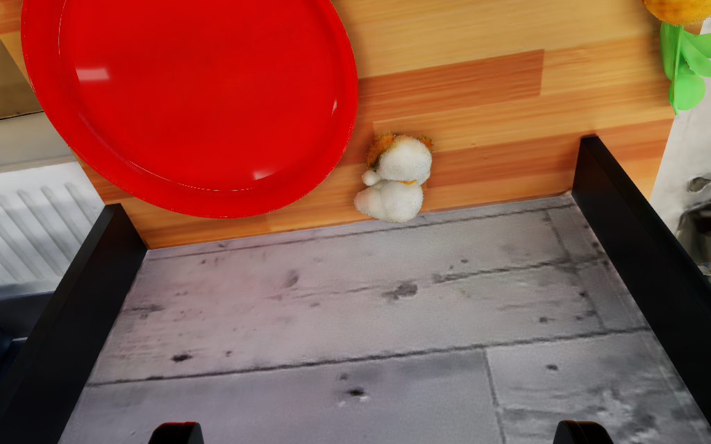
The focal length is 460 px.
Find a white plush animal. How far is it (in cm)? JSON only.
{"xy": [394, 161], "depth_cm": 28.2}
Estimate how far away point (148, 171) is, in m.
0.317
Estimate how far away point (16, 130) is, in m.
0.379
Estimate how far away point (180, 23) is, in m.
0.256
